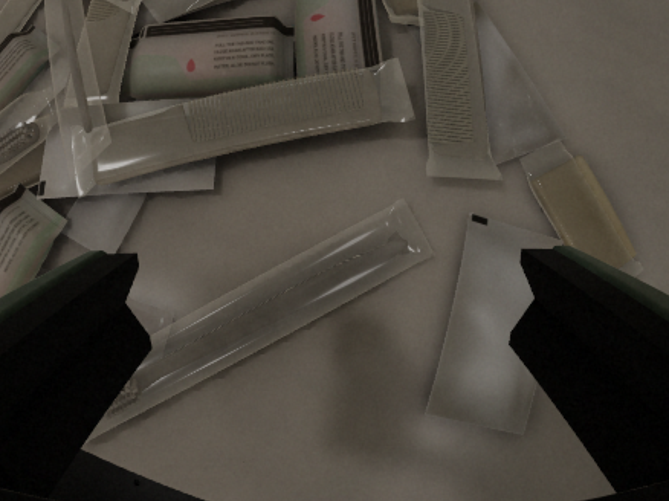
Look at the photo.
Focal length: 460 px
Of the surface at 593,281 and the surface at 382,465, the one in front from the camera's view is the surface at 593,281.
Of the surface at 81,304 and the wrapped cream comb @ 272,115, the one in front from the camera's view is the surface at 81,304.
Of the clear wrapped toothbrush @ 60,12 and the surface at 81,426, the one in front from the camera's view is the surface at 81,426.
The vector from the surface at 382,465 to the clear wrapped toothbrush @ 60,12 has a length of 29 cm.
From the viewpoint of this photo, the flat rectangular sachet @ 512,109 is 21 cm away.
